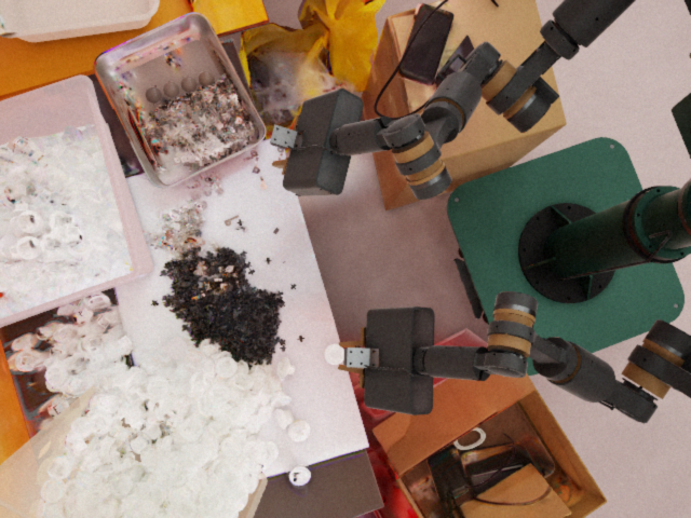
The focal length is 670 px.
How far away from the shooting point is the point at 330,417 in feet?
3.457

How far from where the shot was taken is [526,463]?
52.97 inches

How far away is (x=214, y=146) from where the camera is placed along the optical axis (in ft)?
3.482

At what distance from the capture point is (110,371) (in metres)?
1.020

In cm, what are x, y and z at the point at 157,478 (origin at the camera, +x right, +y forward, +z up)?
(-27.6, 97.7, -32.2)

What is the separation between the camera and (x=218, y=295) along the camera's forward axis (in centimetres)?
104.9

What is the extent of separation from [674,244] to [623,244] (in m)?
0.111

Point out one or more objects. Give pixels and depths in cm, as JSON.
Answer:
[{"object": "pink plastic bin", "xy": [49, 107], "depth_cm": 96.9}, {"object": "white sheet", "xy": [292, 259], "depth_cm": 107.5}]

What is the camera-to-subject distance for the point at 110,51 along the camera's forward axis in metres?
1.048

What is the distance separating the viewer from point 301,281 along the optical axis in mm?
1073

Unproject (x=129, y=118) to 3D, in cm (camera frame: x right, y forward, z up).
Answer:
(-35.1, 108.1, 22.8)

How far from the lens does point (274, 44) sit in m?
1.782

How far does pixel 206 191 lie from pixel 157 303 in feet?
0.639

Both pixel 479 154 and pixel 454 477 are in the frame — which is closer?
pixel 454 477

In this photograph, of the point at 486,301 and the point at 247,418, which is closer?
the point at 247,418

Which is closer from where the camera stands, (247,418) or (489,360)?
(489,360)

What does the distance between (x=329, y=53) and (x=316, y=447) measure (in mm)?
1090

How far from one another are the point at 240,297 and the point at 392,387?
29.5 centimetres
